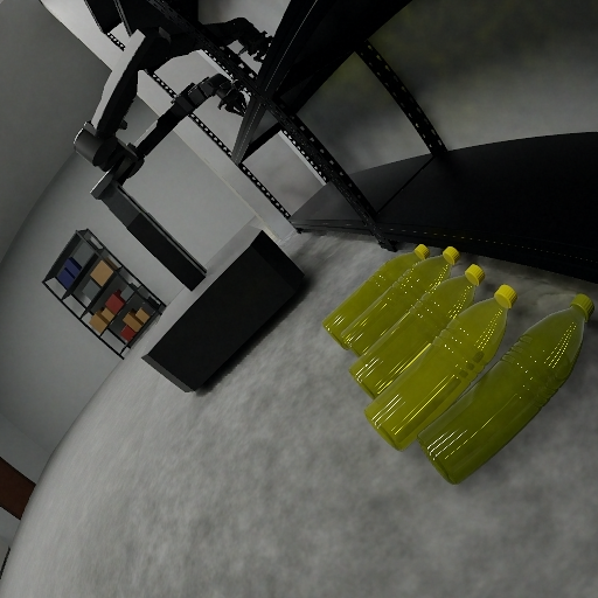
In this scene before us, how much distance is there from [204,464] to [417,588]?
1.974ft

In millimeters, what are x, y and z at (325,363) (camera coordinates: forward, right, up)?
(647, 57, -142)

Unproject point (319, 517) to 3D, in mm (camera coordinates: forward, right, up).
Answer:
(366, 30, -326)

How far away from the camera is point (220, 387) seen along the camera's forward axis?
0.935 m

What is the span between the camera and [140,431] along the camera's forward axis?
1.185m

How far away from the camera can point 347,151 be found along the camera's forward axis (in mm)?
1239

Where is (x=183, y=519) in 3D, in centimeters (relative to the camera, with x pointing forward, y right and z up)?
(54.5, -27.3, -52.3)

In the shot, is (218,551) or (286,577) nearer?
(286,577)

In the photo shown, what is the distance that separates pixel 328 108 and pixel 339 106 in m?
0.074

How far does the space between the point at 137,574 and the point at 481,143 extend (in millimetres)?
1458

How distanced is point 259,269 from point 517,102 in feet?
2.729

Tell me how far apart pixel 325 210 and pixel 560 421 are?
1.075 meters

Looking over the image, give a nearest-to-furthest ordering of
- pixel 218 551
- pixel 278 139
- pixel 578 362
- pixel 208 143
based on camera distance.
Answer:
pixel 578 362
pixel 218 551
pixel 208 143
pixel 278 139

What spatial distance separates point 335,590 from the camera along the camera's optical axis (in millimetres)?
254

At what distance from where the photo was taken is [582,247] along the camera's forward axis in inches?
9.65

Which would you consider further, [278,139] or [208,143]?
[278,139]

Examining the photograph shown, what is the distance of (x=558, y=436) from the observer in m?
0.222

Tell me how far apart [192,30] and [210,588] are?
120.5 centimetres

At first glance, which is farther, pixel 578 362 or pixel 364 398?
pixel 364 398

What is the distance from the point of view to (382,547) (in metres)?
0.273

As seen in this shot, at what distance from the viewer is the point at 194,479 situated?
643 mm

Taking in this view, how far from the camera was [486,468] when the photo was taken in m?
0.265

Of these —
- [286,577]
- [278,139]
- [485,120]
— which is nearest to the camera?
[286,577]
